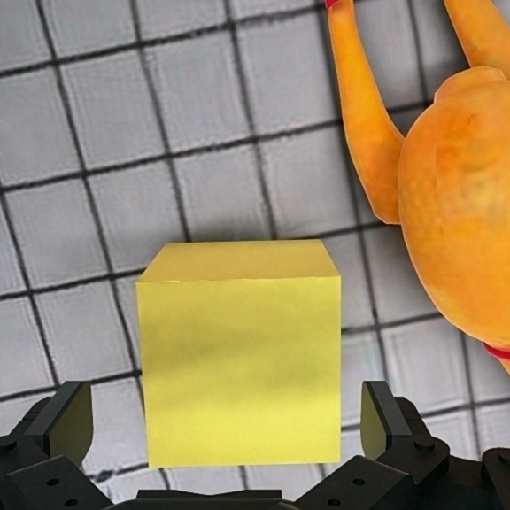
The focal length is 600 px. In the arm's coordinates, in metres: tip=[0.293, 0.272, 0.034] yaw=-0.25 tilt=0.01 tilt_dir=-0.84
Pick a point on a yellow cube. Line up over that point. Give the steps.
Yellow cube: pixel (247, 382)
Going straight down, the gripper lands at: (230, 377)
Offset right in the image: about 0.007 m
Offset up in the image: about -0.002 m
Image right, in the arm's axes = (cos(yaw), sin(yaw)) = (cos(-0.25), sin(-0.25)) = (0.969, -0.247)
Image up, in the arm's axes = (-sin(yaw), cos(yaw)) = (0.247, 0.969)
Move = offset right * image right + offset up * image up = 0.007 * (0.969, -0.247) + (-0.002) * (0.247, 0.969) = (0.006, -0.004) m
New position = tip + move = (0.293, 0.272) + (0.006, -0.004) = (0.299, 0.268) m
Length of the move = sqrt(0.006^2 + (-0.004)^2) = 0.007 m
Lined up to begin with (within 0.02 m)? 0.007 < 0.02, so yes
